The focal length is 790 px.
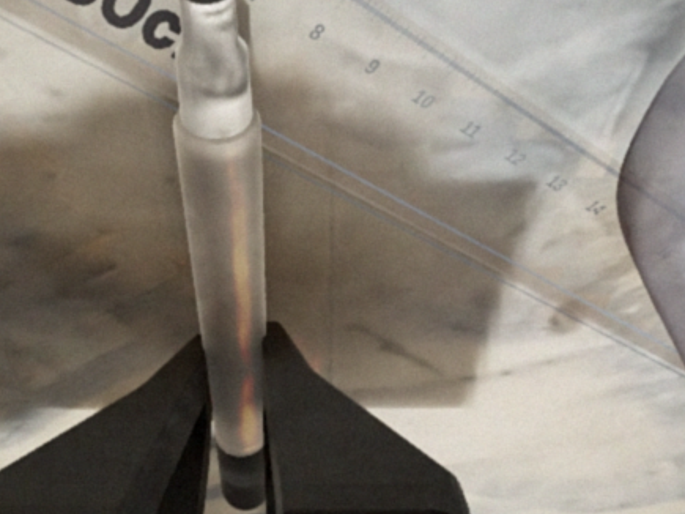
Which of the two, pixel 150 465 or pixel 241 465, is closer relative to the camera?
pixel 150 465

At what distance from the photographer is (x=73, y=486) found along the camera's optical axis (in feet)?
0.279

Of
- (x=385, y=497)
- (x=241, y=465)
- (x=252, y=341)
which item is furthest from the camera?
(x=241, y=465)

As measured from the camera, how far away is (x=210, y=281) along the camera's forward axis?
4.84 inches

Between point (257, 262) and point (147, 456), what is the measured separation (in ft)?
0.127

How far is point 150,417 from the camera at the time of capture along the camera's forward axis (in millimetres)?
107

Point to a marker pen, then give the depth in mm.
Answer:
(210,204), 109 mm

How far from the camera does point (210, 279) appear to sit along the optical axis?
0.402ft

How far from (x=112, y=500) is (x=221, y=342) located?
0.179ft

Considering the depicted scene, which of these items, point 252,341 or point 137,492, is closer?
point 137,492

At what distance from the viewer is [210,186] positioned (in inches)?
4.20

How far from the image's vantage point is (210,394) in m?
0.153

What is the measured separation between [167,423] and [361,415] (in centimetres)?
2.7

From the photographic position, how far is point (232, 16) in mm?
92

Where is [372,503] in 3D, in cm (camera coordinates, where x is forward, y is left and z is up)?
(8.0, -0.3, -2.5)

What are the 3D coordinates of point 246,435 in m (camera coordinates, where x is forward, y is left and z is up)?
(0.161, 0.020, -0.037)

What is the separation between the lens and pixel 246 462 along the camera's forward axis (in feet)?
0.558
